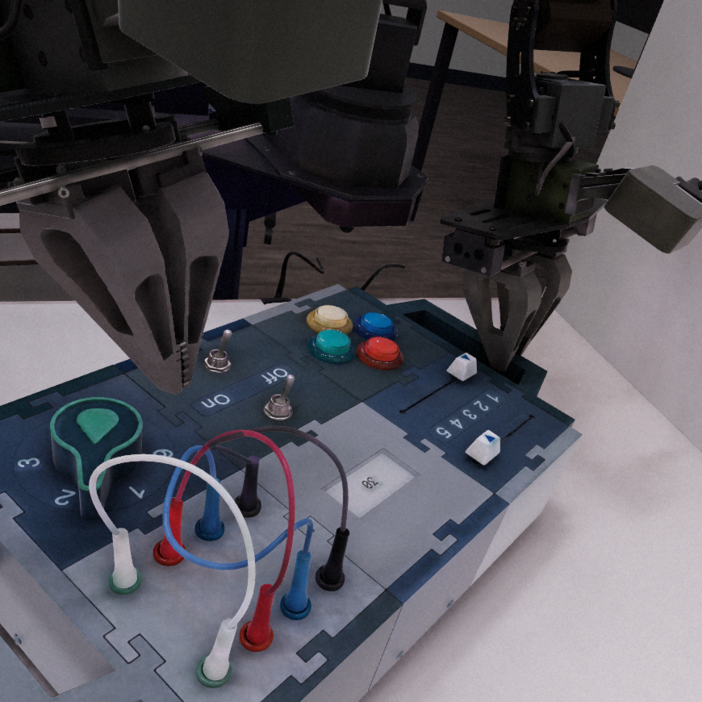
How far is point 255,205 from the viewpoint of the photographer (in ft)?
2.77

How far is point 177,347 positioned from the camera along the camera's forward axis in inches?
10.68

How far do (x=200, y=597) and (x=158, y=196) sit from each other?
16.5 cm

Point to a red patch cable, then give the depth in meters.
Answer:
(272, 588), 0.261 meters

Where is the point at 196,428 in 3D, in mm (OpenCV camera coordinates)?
(-85, 43, 385)

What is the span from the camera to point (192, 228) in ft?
0.83

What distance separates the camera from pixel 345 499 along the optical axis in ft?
0.97

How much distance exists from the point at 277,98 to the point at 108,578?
0.22 meters

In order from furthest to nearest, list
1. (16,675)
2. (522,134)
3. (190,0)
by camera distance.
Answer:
(522,134) → (16,675) → (190,0)

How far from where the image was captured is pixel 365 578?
0.32 metres

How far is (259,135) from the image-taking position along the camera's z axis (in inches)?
28.95

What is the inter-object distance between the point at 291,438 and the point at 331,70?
0.25 metres

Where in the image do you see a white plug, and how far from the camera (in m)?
(213, 666), 0.259 m

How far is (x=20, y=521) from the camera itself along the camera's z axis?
0.31 m

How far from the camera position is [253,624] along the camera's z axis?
275 mm

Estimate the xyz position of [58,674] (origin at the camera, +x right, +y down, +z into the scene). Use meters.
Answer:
(-0.132, 0.147, 0.312)

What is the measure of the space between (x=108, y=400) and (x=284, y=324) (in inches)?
6.29

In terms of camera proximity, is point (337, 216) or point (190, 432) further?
point (337, 216)

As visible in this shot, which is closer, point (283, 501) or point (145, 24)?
point (145, 24)
